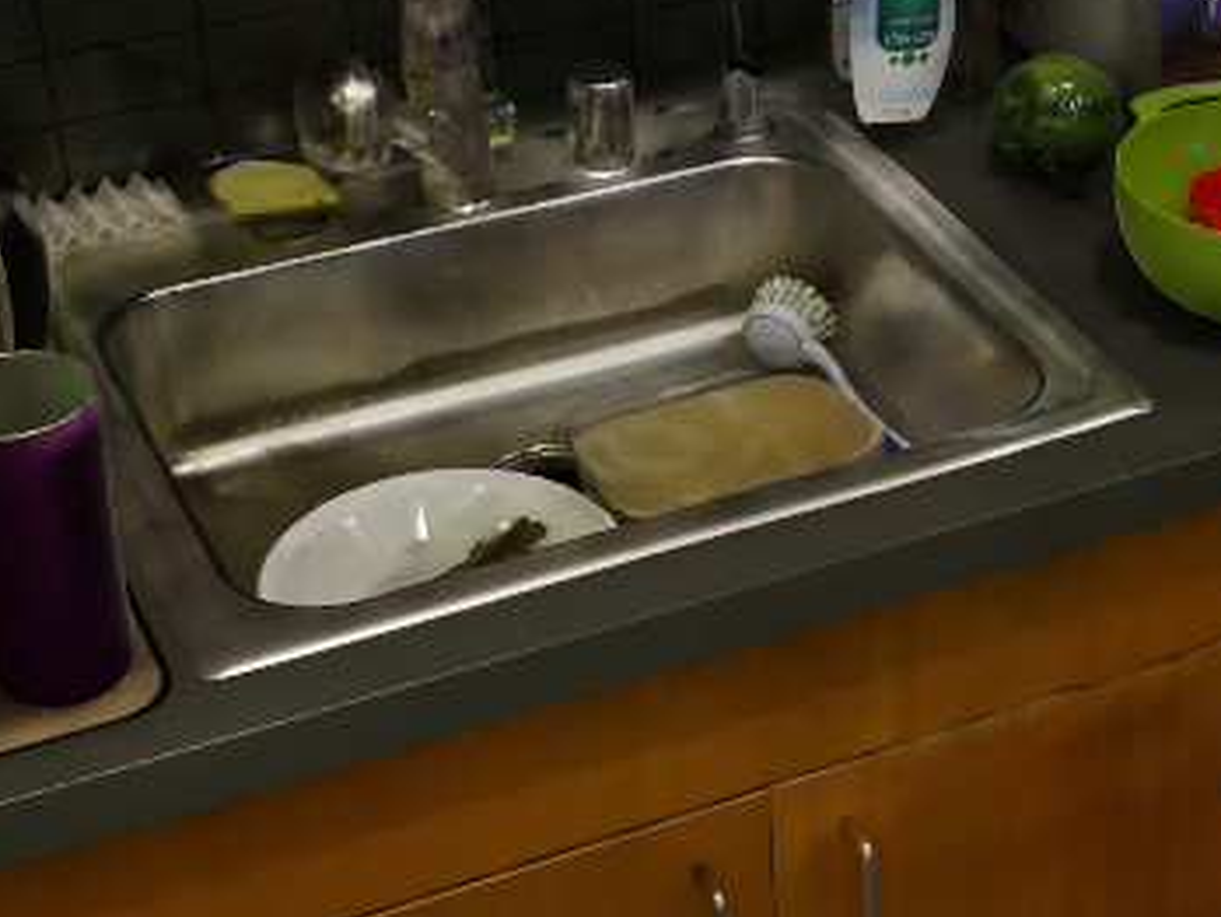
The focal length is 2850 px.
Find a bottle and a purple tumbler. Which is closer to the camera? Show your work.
Bottle: at (911, 57), depth ≈ 186.9 cm
Purple tumbler: at (19, 439), depth ≈ 129.4 cm
Comparison: 129.4 < 186.9
Closer to the camera: purple tumbler
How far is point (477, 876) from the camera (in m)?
1.526
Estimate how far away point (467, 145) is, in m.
1.799
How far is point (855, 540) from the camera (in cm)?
151.6
